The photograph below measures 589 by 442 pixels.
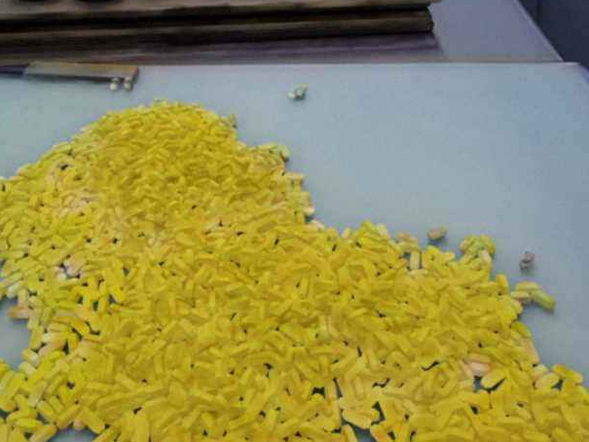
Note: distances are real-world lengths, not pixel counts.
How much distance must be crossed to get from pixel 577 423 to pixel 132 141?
0.604 feet

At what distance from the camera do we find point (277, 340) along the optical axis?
0.165 metres

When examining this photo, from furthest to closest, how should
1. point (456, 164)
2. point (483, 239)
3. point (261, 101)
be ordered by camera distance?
point (261, 101), point (456, 164), point (483, 239)

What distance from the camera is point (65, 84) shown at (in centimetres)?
28.0

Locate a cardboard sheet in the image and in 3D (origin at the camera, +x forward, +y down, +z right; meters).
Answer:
[106, 55], at (0.299, -0.086, -0.098)

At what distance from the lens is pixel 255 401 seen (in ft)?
0.500

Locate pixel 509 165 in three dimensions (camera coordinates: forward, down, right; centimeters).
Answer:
(23.6, -2.2, 8.6)

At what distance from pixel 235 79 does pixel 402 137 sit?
0.089 meters

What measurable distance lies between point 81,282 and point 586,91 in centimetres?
24.0

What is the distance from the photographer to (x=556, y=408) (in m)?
0.154

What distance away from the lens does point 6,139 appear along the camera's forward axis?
24.7cm

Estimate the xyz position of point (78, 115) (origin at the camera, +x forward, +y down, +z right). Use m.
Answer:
(0.261, -0.048, -0.098)

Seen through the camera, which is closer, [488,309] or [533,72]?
[488,309]

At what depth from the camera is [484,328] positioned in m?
0.171

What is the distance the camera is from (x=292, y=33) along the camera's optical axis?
30.4 centimetres

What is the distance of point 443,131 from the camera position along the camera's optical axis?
25.3 cm

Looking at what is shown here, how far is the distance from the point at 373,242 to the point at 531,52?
0.177m

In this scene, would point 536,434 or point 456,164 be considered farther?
point 456,164
